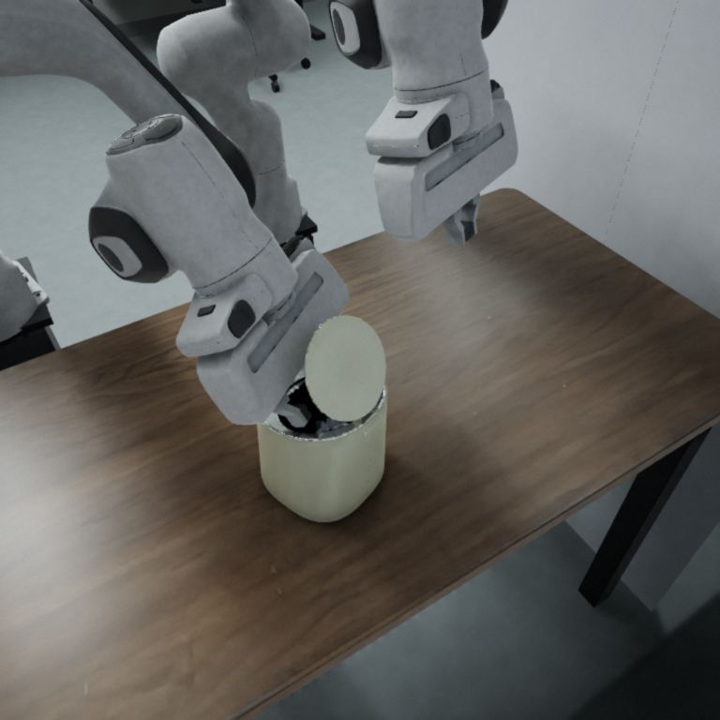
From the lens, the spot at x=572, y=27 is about 38.4 in away.
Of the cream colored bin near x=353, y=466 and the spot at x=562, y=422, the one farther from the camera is the spot at x=562, y=422.
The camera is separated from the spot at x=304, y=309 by 24.2 in.
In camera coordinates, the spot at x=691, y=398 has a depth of 32.6 in.
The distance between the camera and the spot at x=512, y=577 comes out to 56.7 in.
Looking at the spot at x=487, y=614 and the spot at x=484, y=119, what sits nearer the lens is the spot at x=484, y=119.
